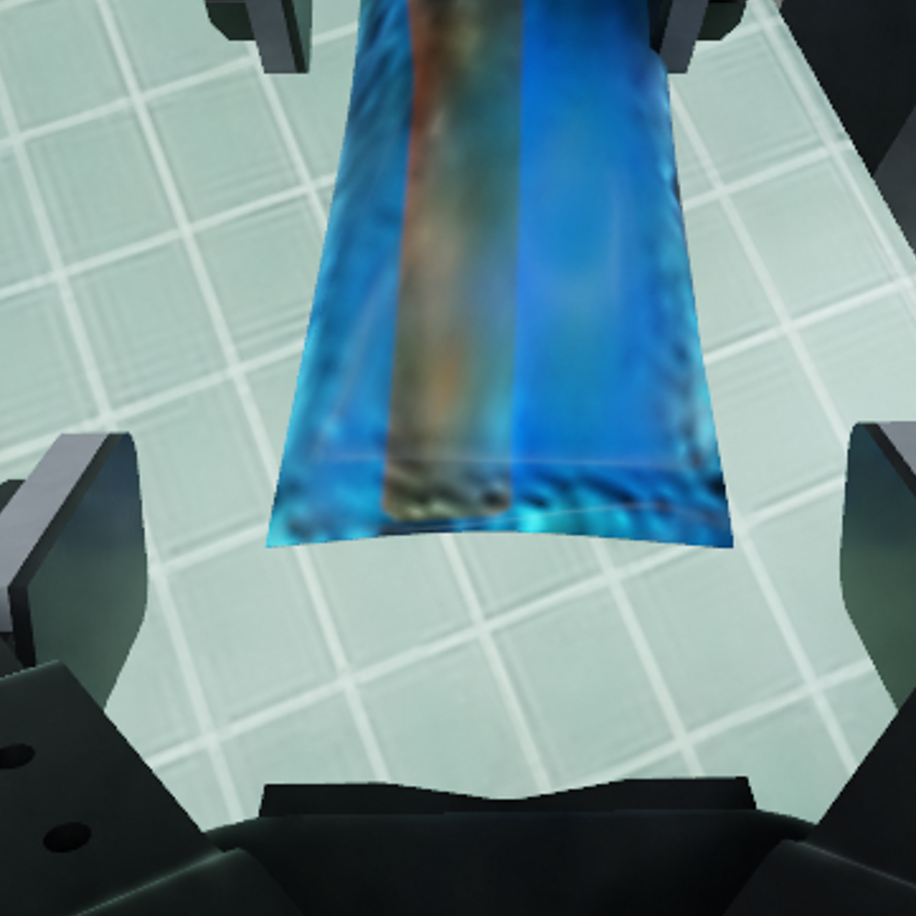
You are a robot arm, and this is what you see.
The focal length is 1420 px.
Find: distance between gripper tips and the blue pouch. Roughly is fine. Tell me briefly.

The separation between the fingertips and the blue pouch measures 5 centimetres.

